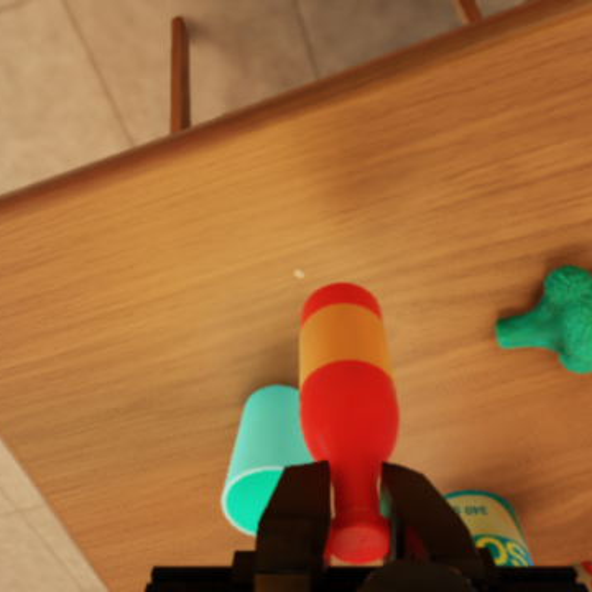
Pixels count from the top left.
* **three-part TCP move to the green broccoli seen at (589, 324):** 11 centimeters to the right, 2 centimeters up, 11 centimeters forward
